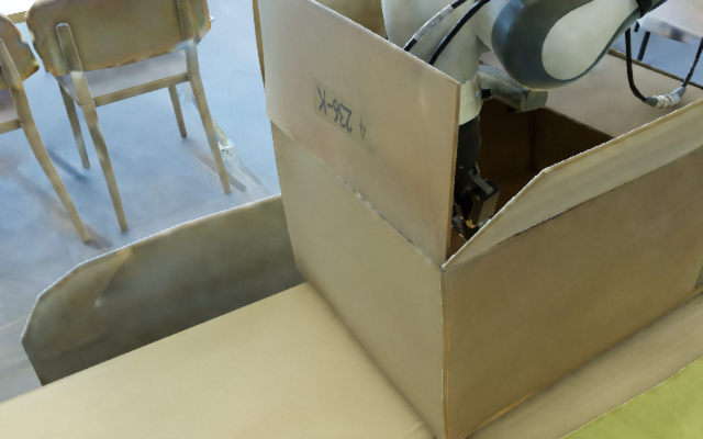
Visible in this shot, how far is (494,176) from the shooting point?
1107 mm

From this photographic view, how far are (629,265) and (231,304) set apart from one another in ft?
2.051

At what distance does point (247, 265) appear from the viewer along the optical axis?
3.575ft

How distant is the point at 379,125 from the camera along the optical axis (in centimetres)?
59.5

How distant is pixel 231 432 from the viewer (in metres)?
0.772

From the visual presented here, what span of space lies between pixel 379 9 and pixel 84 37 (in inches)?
54.84

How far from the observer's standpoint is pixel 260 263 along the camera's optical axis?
110.3 centimetres

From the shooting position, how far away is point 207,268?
1.049 meters

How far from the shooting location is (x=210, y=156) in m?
2.659

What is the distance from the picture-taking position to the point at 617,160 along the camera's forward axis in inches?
20.78

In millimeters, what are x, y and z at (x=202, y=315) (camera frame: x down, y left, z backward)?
(154, 239, -1096)

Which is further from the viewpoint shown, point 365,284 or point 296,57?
point 365,284

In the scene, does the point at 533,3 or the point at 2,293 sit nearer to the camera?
the point at 533,3

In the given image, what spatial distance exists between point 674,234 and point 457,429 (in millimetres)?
331

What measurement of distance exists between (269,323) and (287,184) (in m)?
0.189

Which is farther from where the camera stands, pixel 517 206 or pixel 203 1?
pixel 203 1

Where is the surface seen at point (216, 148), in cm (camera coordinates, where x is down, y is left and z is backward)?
(-24.3, 46.1, -234.3)
